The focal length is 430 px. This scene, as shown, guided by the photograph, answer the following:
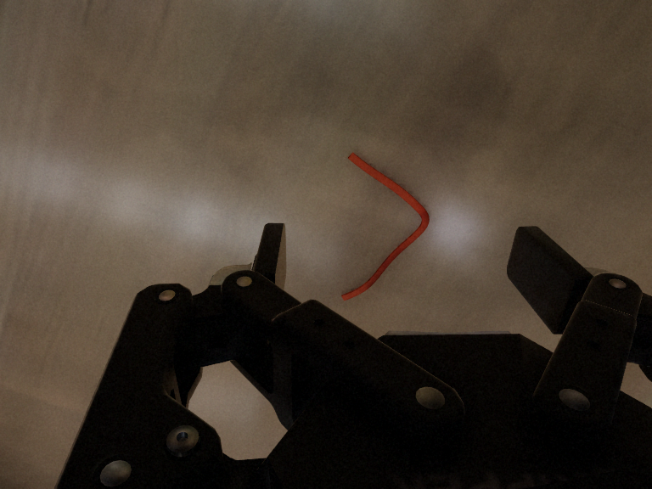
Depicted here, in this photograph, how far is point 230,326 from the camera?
108 mm

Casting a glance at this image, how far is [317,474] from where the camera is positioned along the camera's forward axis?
66mm

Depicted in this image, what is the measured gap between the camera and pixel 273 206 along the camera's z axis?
19.2 centimetres

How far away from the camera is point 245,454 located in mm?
270

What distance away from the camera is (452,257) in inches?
8.09

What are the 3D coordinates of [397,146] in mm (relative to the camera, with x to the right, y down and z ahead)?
(30, -42, 180)

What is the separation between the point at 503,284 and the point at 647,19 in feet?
0.40

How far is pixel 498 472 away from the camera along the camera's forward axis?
6.7 centimetres

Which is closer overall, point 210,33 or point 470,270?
point 210,33

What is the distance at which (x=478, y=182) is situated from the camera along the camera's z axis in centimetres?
18.8

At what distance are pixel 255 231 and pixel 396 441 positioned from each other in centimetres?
14.0

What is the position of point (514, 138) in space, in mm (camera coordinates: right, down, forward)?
(79, -45, 179)

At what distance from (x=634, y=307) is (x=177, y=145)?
0.17m

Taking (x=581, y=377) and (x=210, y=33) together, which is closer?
(x=581, y=377)

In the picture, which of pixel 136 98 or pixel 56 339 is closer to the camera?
pixel 136 98

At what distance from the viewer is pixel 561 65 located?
167 mm

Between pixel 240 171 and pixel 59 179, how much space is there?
79 millimetres
